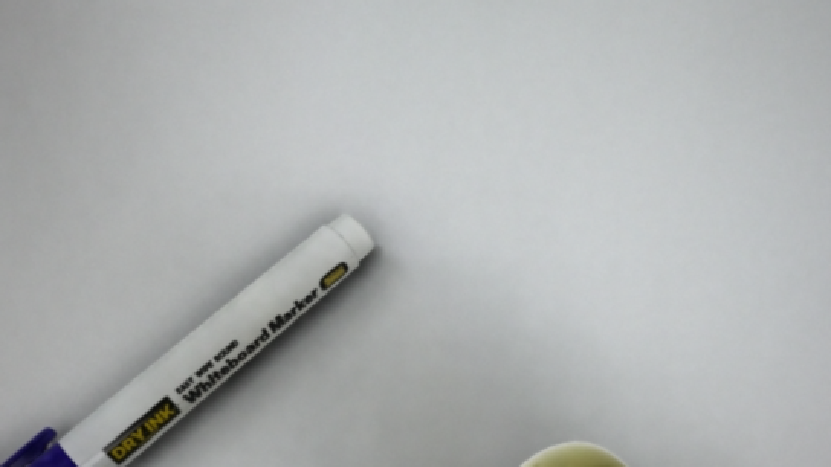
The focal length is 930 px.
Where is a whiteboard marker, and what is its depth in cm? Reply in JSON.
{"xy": [258, 313], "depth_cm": 24.1}
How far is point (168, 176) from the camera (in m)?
0.266
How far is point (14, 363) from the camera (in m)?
0.244
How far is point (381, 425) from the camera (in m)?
0.251
